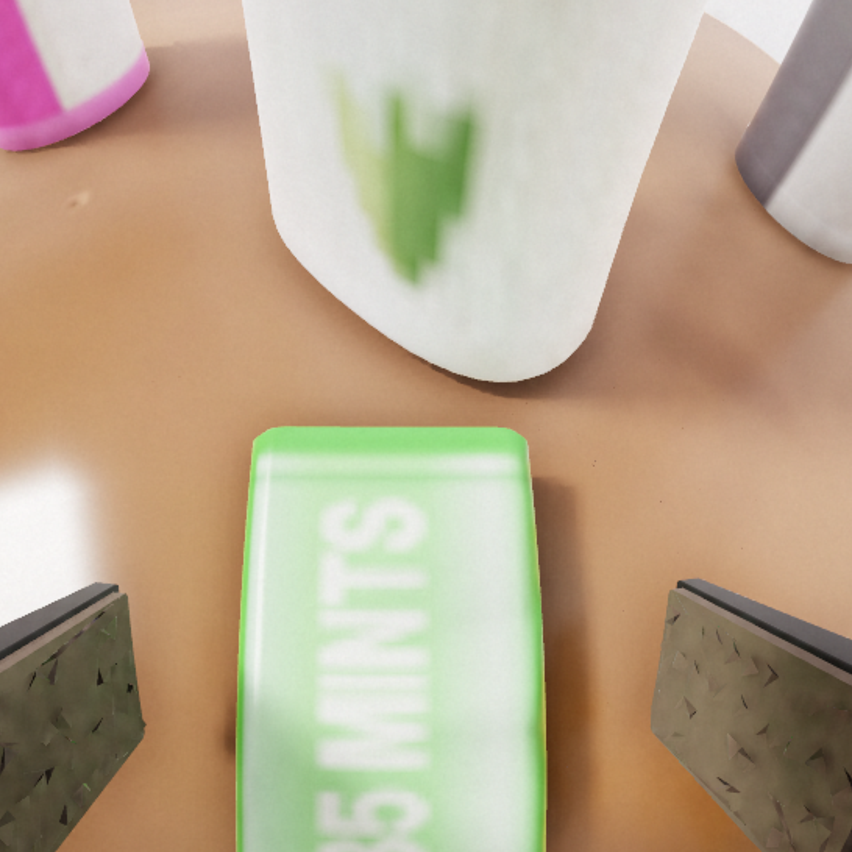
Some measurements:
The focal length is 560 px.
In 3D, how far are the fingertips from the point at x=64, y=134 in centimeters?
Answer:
~20.1 centimetres
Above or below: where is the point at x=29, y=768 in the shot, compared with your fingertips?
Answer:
below
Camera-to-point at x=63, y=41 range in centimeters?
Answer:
~13.3 centimetres
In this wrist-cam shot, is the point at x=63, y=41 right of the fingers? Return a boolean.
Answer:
false
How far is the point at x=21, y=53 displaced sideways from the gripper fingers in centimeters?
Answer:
left by 11.8 centimetres
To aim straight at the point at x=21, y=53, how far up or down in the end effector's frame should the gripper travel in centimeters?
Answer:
up by 15.5 centimetres
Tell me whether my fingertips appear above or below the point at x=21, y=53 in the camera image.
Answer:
below
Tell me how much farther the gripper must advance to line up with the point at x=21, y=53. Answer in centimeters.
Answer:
~5.0 centimetres
